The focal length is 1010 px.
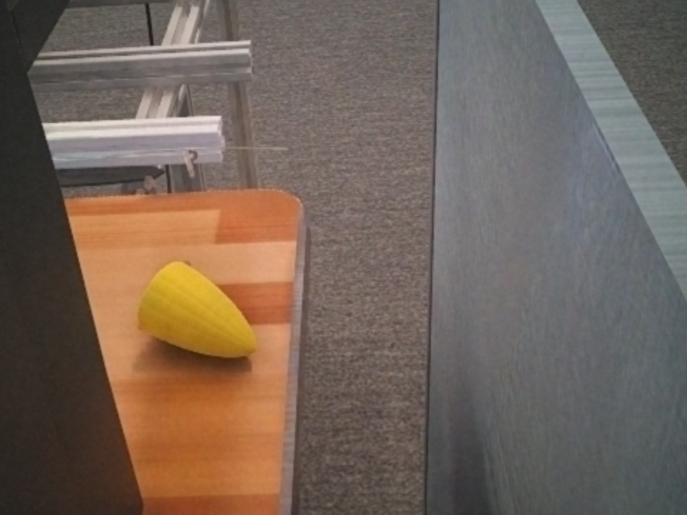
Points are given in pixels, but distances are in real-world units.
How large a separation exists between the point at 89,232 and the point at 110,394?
18.9 centimetres

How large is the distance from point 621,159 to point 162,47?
1.528 ft

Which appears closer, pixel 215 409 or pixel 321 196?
pixel 215 409

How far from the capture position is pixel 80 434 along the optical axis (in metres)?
0.271

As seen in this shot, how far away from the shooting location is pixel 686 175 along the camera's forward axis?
146.8cm

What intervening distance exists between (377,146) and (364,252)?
0.285 metres

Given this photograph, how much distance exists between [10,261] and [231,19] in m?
0.786

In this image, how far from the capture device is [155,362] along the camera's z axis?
396mm

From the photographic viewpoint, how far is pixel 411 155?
155.9 cm

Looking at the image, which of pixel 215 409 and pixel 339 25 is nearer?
pixel 215 409

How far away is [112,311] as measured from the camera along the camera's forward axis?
0.425 metres

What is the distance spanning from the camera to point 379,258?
1.344 meters

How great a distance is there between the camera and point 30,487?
0.761 ft

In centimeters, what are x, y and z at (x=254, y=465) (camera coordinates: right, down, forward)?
(-3.1, 7.2, 35.0)

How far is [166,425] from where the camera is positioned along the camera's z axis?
0.368 m

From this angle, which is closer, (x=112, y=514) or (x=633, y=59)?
(x=112, y=514)

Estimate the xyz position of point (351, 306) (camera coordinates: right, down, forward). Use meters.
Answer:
(0.010, 0.061, 1.263)
